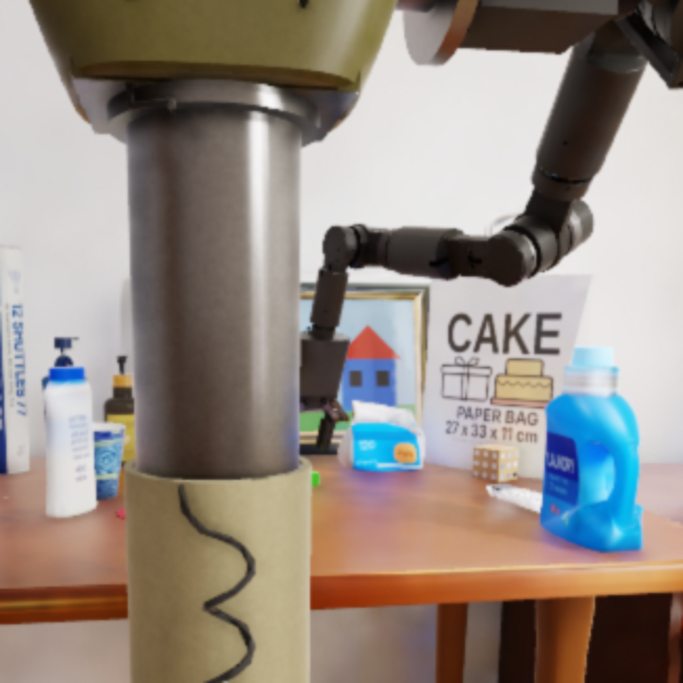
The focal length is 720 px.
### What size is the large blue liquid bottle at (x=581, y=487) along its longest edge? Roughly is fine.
22 centimetres.

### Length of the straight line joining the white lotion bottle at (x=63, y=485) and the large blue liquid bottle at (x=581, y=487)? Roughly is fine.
Just about 67 centimetres.

